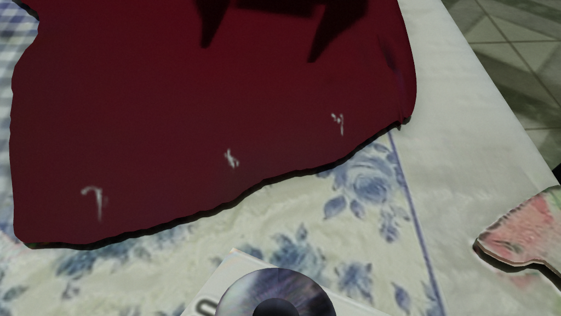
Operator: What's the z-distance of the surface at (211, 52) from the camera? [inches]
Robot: Maybe 9.6 inches.
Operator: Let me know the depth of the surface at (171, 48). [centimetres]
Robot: The camera is 24.3 centimetres from the surface at (171, 48).
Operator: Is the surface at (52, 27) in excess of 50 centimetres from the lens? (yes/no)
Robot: No
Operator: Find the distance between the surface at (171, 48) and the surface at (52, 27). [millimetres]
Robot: That's roughly 76 millimetres.
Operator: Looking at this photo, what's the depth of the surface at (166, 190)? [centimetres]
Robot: Estimated at 18.5 centimetres.
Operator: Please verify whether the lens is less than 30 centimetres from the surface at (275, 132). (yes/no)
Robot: Yes
